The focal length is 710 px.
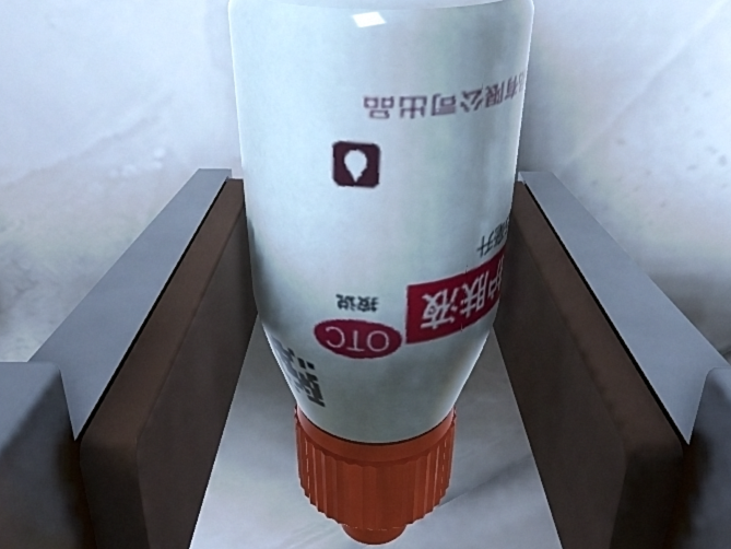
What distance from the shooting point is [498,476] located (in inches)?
5.85

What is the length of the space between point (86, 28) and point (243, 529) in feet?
0.360

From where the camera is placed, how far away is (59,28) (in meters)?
0.102

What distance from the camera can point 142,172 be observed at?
0.114m

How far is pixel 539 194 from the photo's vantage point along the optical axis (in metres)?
0.073

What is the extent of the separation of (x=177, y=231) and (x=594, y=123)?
2.81 inches

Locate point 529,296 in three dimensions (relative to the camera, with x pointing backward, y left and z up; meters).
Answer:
(-0.062, -0.014, -0.002)

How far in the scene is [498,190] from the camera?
0.065m

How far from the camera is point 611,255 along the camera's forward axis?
0.060m

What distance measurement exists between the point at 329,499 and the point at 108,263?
62mm

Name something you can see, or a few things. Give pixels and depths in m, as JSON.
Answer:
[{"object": "white bottle", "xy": [395, 211], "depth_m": 0.060}]

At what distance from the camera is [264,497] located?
15.3 centimetres

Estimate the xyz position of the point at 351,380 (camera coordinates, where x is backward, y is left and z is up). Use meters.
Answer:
(-0.071, 0.001, -0.011)

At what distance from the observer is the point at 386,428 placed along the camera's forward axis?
7.7 cm

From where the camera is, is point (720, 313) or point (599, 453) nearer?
point (599, 453)

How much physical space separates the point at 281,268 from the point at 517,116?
2.6 cm

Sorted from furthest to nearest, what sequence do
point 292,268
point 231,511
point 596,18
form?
point 231,511
point 596,18
point 292,268

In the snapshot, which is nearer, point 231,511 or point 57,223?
point 57,223
